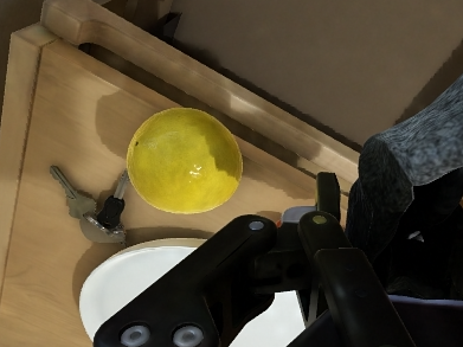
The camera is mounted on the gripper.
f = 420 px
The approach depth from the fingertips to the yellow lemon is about 5.6 cm.
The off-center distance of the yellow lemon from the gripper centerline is 9.0 cm to the left.
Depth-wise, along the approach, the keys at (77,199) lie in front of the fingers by 12.9 cm.
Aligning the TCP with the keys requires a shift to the left.
